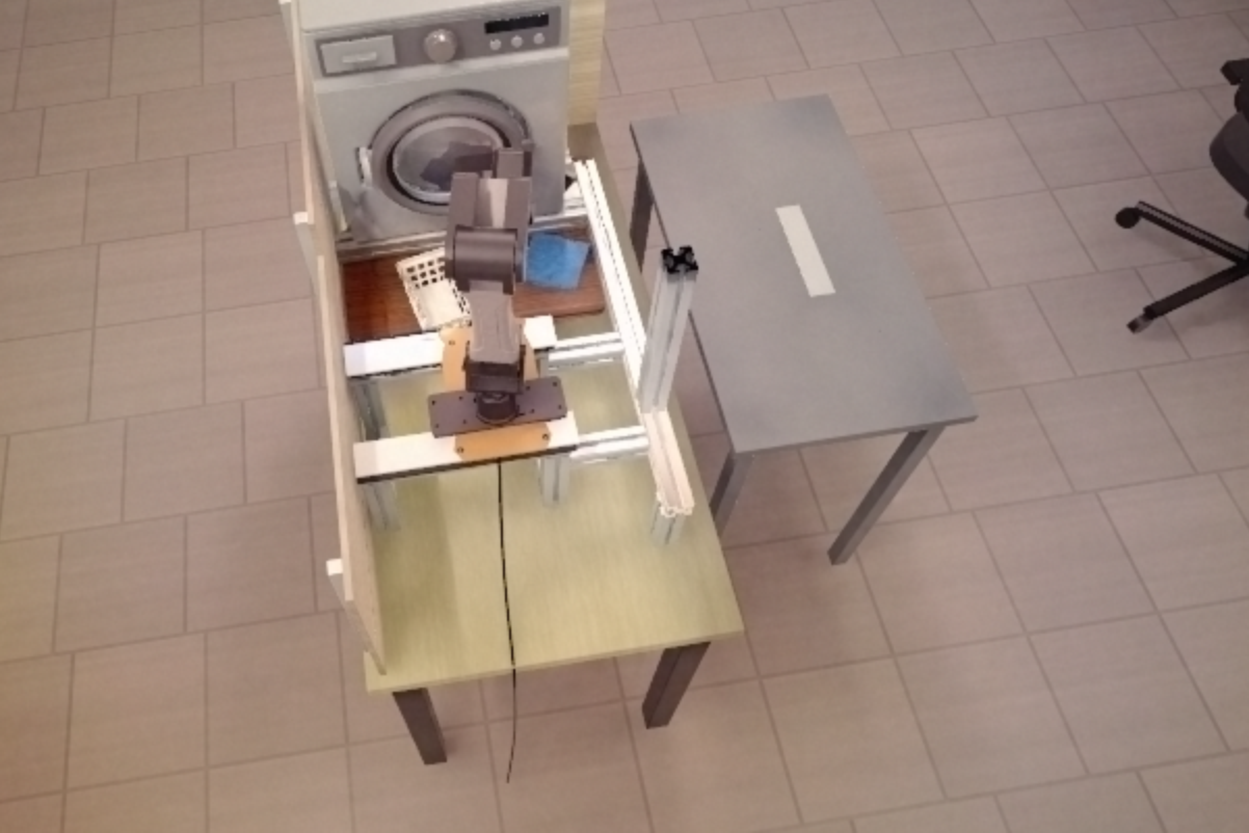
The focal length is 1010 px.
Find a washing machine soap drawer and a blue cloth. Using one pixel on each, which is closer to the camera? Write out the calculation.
Washing machine soap drawer: pixel (350, 52), depth ≈ 141.1 cm
Blue cloth: pixel (553, 256), depth ≈ 174.7 cm
Depths: 141.1 < 174.7
Answer: washing machine soap drawer
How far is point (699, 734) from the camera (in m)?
2.16
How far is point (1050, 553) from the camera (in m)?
2.34
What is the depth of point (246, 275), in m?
2.86
